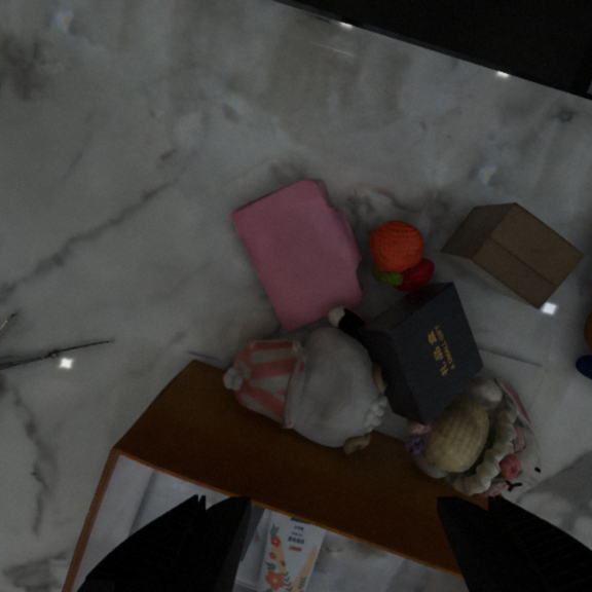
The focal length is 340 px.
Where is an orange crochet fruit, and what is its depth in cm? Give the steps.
Location: (412, 274)
Edges: (384, 223), (411, 290)
Span in the image = sqrt((411 - 384)^2 + (290 - 223)^2) = 72 px
Actual span: about 5.3 cm
Depth = focal length * actual span / span in the image = 340 * 5.3 / 72 = 25.0 cm
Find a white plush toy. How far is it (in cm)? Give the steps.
Location: (308, 395)
Edges: (262, 414), (379, 365)
Span in the image = sqrt((379 - 262)^2 + (414 - 365)^2) = 127 px
Actual span: about 8.9 cm
Depth = focal length * actual span / span in the image = 340 * 8.9 / 127 = 23.8 cm
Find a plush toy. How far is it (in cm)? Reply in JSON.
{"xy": [510, 452], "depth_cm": 21.6}
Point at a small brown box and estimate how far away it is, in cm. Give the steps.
Location: (515, 273)
Edges: (465, 217), (558, 286)
Span in the image = sqrt((558 - 465)^2 + (286 - 217)^2) = 116 px
Actual span: about 7.8 cm
Depth = focal length * actual span / span in the image = 340 * 7.8 / 116 = 22.9 cm
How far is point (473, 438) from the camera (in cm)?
22.4
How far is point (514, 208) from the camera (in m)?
0.203
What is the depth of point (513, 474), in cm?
21.8
